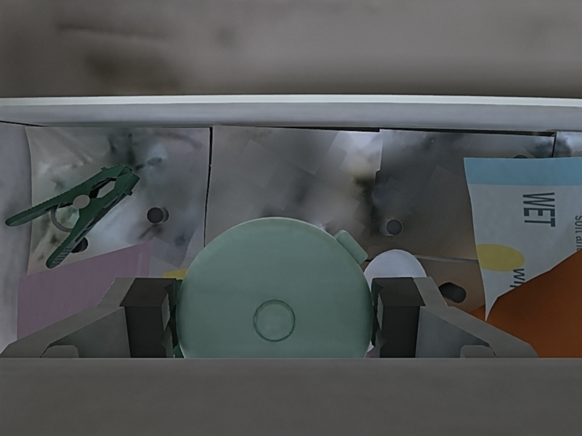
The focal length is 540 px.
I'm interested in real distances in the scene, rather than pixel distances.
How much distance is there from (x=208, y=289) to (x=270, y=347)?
21 millimetres

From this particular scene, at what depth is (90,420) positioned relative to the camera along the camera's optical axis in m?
0.07

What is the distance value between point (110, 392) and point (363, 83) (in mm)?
220

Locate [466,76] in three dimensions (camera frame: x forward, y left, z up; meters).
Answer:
(0.267, -0.087, 0.070)

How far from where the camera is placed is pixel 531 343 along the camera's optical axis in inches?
7.90

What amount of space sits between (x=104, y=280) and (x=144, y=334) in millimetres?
102

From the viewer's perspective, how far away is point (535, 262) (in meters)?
0.21

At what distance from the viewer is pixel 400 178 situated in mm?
240

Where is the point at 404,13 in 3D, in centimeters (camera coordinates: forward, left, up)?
(26.6, -5.6, 10.1)

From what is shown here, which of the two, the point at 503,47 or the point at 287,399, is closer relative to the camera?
the point at 287,399

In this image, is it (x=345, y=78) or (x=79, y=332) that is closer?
(x=79, y=332)

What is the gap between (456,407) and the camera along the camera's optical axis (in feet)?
0.25

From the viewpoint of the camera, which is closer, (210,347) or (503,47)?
(210,347)

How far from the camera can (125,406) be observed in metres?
0.07

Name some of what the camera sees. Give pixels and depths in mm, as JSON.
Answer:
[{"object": "green peg", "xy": [86, 205], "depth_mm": 216}]

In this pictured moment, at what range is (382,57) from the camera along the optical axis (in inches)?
10.51

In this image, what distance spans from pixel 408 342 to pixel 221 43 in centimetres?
19.4

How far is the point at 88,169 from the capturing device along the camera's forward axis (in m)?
0.23
